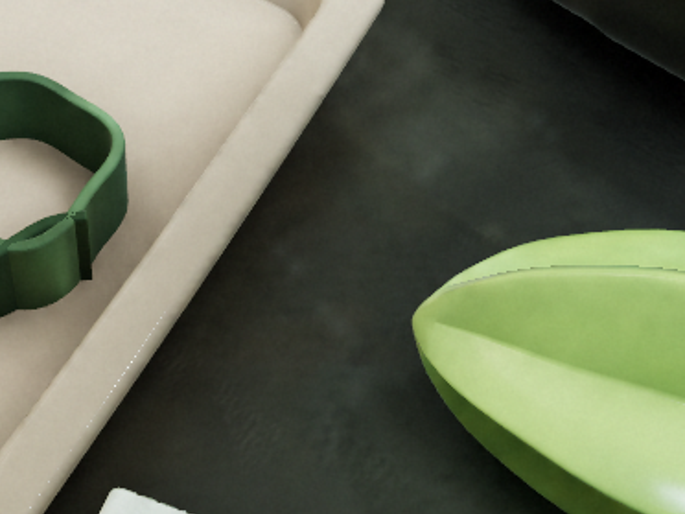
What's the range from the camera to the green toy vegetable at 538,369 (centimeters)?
The green toy vegetable at 538,369 sits about 17.8 centimeters away.
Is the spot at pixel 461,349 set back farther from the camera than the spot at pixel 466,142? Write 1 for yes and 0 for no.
0
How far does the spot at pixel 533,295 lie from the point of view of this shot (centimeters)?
The spot at pixel 533,295 sits about 17.7 centimeters away.
